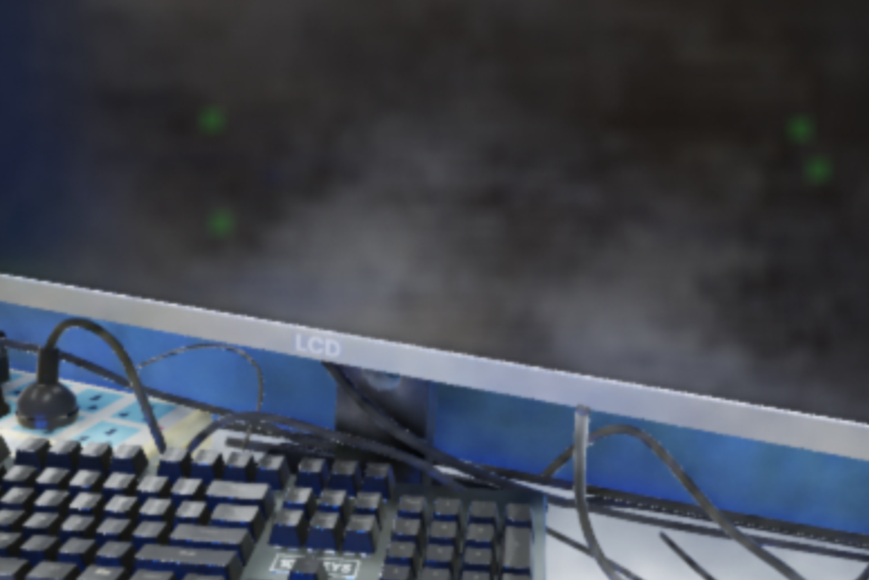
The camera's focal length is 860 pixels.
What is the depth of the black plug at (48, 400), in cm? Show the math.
Physical size ≈ 5.1 cm
Edge pixels: (48, 349), (48, 429)
Size in the image = 429 − 349 = 80 px
Depth = focal length × physical size / size in the image = 860 × 5.1 / 80 = 54.8 cm
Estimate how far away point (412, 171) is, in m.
0.384
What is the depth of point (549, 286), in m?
0.381
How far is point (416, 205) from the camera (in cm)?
38.8
